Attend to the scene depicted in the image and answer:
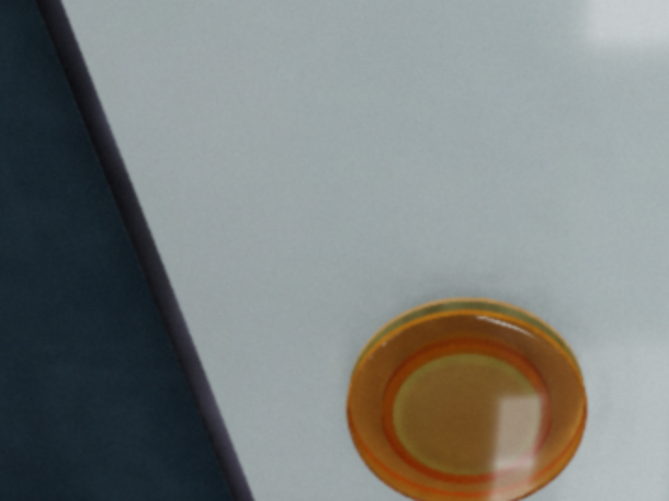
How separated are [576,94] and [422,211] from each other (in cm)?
2.3

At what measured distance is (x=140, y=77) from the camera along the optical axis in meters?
0.148

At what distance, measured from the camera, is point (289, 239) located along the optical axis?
0.156 meters

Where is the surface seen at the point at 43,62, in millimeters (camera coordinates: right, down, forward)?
(-33, -22, 154)

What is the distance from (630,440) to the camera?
166mm

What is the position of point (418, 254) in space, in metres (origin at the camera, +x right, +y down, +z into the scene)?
(0.010, 0.000, 0.155)

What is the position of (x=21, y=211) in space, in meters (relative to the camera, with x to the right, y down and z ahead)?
(-0.038, -0.005, 0.164)

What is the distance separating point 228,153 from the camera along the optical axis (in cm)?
15.1

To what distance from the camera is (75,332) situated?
0.172m

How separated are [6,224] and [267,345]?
0.035 m

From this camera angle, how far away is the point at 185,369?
166 mm

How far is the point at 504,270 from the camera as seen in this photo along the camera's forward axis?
6.12 inches

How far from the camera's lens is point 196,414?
17.6cm

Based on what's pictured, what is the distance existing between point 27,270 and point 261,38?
46 mm

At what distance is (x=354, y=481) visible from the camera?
0.566 feet
